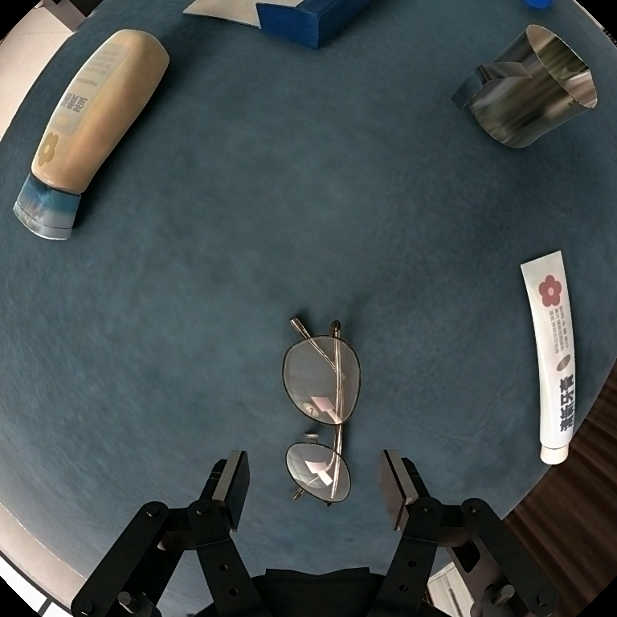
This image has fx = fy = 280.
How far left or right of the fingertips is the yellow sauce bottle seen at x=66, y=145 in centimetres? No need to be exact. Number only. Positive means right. -15
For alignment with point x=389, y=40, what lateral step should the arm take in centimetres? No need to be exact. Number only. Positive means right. +6
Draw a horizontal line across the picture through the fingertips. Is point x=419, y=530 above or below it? below
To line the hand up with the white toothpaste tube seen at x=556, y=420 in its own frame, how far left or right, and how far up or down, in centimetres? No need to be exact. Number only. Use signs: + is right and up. (+20, -2)
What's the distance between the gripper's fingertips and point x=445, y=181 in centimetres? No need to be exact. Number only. 18
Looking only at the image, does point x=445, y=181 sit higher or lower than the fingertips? higher
